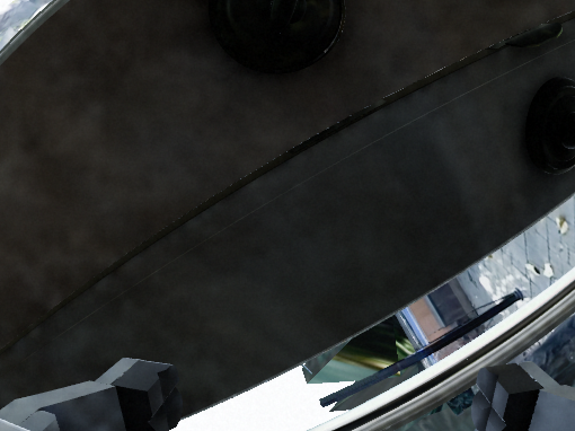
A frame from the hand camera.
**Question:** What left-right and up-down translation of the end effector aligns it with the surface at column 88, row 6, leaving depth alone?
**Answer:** 109 mm to the left, then 141 mm up.

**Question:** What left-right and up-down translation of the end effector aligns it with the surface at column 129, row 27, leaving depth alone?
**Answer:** 89 mm to the left, then 129 mm up.

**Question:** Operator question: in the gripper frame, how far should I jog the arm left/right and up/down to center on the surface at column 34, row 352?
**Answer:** 203 mm to the left, then 54 mm down.

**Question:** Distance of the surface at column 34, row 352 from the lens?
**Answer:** Approximately 196 mm.

